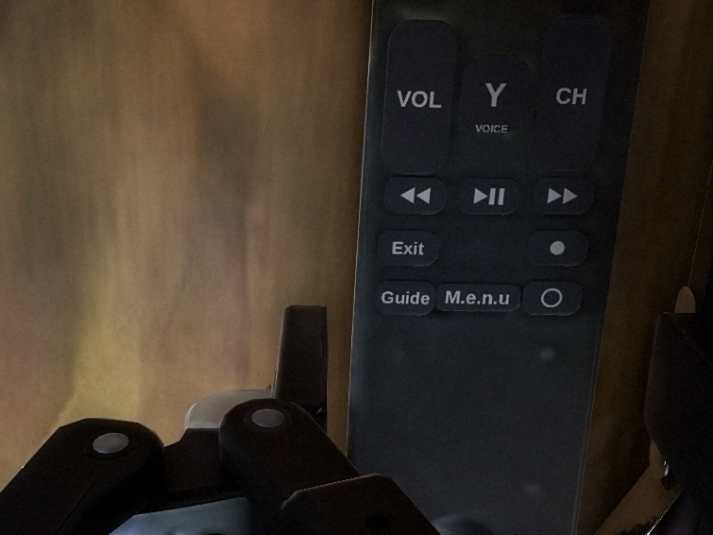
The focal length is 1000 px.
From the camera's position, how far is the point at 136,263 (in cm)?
19.1

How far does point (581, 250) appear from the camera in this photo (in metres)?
0.174

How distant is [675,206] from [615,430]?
0.049 m

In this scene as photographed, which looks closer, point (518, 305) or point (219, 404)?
point (219, 404)

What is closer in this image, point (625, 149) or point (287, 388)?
point (287, 388)

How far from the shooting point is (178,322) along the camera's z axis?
0.196 metres

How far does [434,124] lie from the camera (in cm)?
16.6

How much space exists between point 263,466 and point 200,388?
94mm

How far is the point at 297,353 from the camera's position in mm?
145

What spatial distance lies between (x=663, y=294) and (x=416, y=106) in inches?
2.72

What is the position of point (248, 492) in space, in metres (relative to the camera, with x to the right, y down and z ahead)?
(-0.012, 0.025, 0.111)

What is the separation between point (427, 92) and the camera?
0.164 m

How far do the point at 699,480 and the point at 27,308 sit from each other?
0.412ft

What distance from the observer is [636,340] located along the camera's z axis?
203 millimetres

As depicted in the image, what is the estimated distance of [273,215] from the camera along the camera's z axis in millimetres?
189

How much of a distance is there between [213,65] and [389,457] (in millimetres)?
78

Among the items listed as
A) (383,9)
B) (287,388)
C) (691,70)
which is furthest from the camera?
(691,70)

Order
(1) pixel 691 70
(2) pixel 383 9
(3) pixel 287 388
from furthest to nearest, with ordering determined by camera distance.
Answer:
(1) pixel 691 70 → (2) pixel 383 9 → (3) pixel 287 388

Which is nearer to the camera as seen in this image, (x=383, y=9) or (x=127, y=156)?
(x=383, y=9)

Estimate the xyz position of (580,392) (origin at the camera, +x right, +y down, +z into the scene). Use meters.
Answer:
(0.040, 0.023, 0.182)

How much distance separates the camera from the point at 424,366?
179 mm

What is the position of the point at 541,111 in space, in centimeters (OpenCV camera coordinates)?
(3.1, -2.6, 16.6)

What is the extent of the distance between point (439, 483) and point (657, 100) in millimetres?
81
